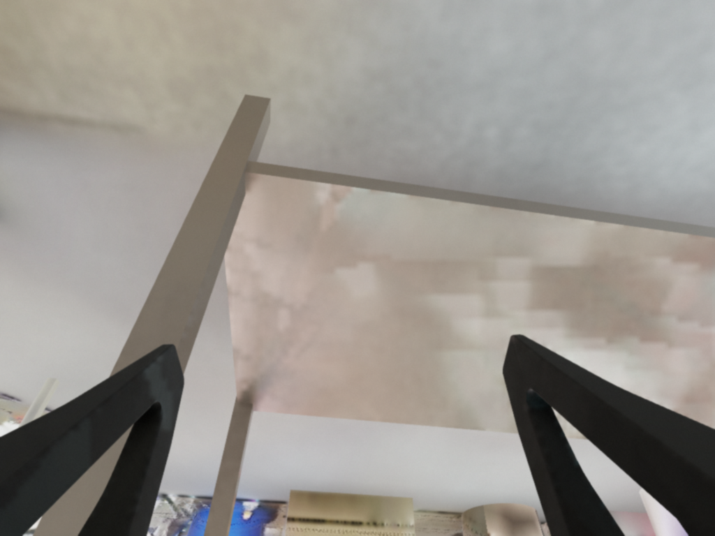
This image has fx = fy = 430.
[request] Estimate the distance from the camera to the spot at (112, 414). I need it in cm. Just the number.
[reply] 8.2
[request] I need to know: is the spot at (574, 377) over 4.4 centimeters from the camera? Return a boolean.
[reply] true
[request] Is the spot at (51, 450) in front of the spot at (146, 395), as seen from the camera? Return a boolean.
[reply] true
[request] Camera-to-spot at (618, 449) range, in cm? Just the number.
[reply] 7.4
